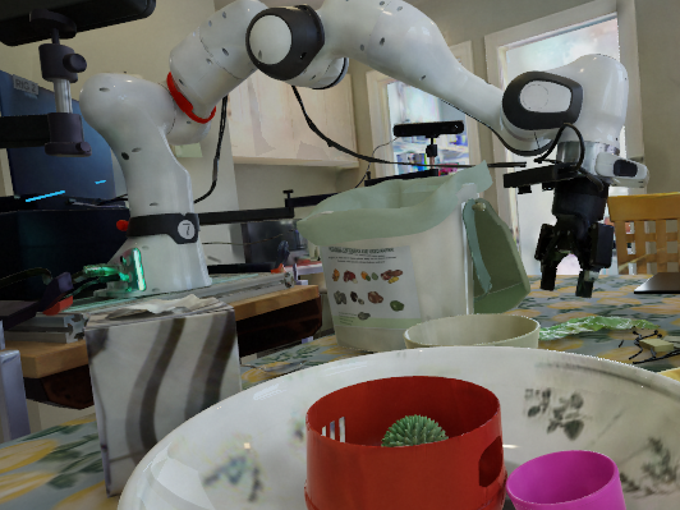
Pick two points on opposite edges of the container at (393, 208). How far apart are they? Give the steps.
True span ≈ 28.7 cm
Edges: (296, 228), (488, 189)
Span in the image = sqrt((488 - 296)^2 + (228 - 189)^2) = 196 px
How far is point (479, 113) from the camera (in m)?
0.865
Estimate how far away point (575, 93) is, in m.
0.718
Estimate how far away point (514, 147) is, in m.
0.854
